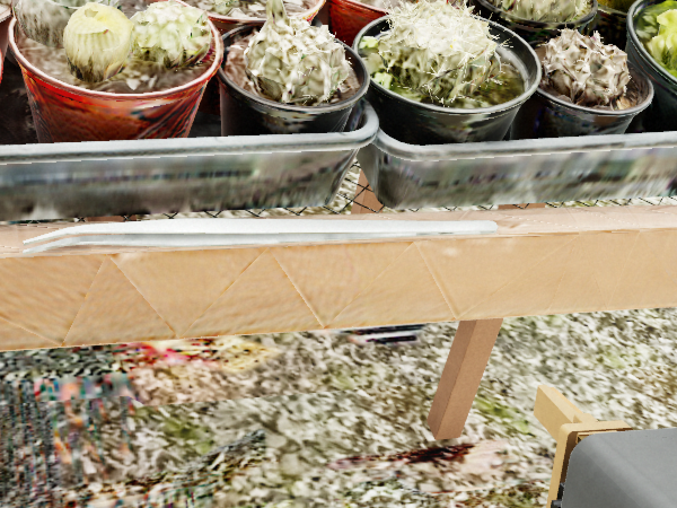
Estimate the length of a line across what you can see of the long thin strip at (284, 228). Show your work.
Physical size ≈ 23.2 cm
Endpoints: (27, 239), (477, 220)
Size in the image = √((477 - 27)² + (239 - 220)²) = 450 px
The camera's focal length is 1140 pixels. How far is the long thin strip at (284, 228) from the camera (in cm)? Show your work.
Depth = focal length · physical size / size in the image = 1140 · 23.2 / 450 = 58.8 cm
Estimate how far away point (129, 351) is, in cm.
147.8
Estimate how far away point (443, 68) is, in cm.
57.2
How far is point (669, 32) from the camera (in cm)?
63.3
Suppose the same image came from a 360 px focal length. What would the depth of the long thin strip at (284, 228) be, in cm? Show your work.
Depth = focal length · physical size / size in the image = 360 · 23.2 / 450 = 18.6 cm
